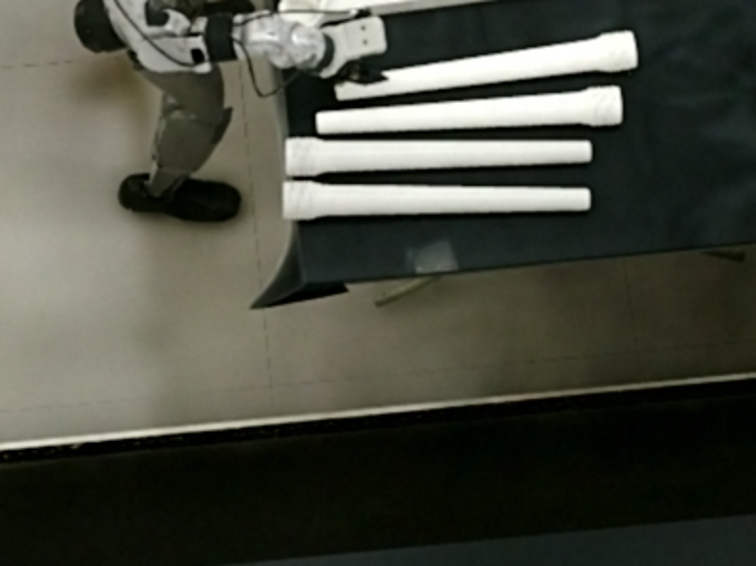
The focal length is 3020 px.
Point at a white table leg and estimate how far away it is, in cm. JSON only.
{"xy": [612, 48], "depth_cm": 430.0}
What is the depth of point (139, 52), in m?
4.14
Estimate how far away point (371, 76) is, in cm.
423.8
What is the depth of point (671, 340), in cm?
498.5
